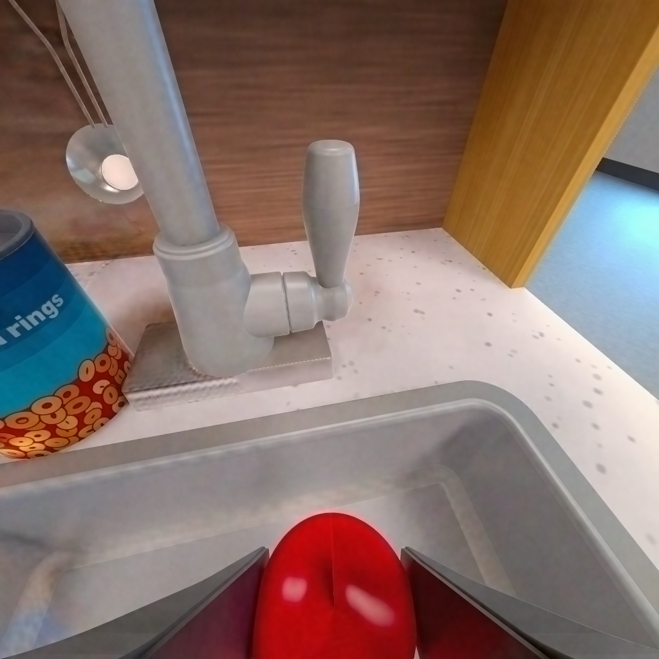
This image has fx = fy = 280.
* **the silver ladle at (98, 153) up/down offset (gripper frame):** 0.157 m up.
* **fingertip-to-silver ladle lateral offset:** 0.134 m to the left.
* **the tap lever vertical displacement from fingertip boresight, wrist camera:** 0.123 m up.
* **range to the silver ladle:** 0.159 m.
* **forward distance from fingertips along the approach axis to the tap lever:** 0.027 m.
